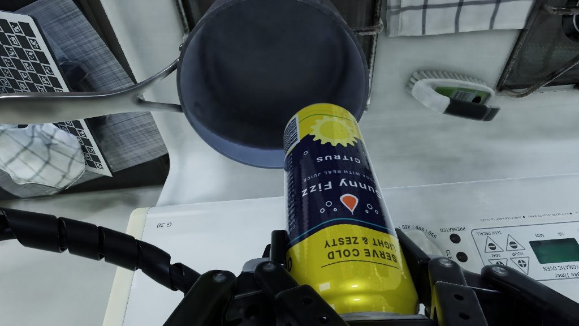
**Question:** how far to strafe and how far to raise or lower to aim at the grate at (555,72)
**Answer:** 29.8 cm to the right, then 11.9 cm up.

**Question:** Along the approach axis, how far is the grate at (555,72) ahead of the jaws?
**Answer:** 18.6 cm.

